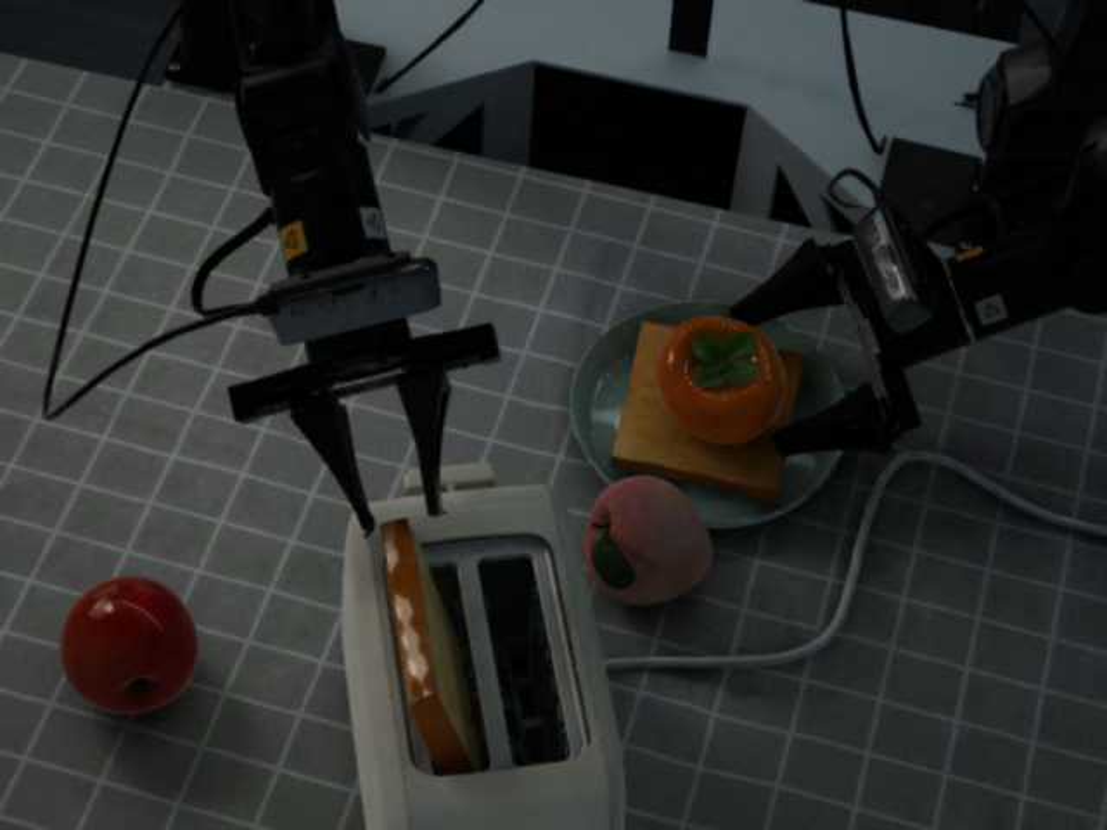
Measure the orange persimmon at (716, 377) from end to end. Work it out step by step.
True size ≈ 8.6 cm
Endpoints: (660, 349), (780, 409)
Size in pixels = sqrt((780 - 660)^2 + (409 - 349)^2) = 134 px
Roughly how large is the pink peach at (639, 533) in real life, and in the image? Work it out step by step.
True size ≈ 7.8 cm
Endpoints: (615, 484), (672, 598)
Size in pixels = sqrt((672 - 615)^2 + (598 - 484)^2) = 127 px
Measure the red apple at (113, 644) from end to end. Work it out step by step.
True size ≈ 8.1 cm
Endpoints: (58, 644), (198, 644)
Size in pixels = 198 - 58 = 140 px
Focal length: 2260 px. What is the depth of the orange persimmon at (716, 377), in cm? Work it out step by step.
Distance = focal length * true size / size in pixels = 2260 * 8.6 / 134 = 145.0 cm
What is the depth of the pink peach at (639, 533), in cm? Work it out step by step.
Distance = focal length * true size / size in pixels = 2260 * 7.8 / 127 = 138.8 cm
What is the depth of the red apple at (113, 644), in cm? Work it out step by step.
Distance = focal length * true size / size in pixels = 2260 * 8.1 / 140 = 130.8 cm
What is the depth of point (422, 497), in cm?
126.7
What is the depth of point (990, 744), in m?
1.373
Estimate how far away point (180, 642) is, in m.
1.316
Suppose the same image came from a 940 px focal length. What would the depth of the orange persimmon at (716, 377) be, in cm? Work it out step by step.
Distance = focal length * true size / size in pixels = 940 * 8.6 / 134 = 60.3 cm
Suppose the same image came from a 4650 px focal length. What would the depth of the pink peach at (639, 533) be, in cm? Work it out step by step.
Distance = focal length * true size / size in pixels = 4650 * 7.8 / 127 = 285.6 cm
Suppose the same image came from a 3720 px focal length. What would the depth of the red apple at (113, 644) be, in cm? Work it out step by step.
Distance = focal length * true size / size in pixels = 3720 * 8.1 / 140 = 215.2 cm
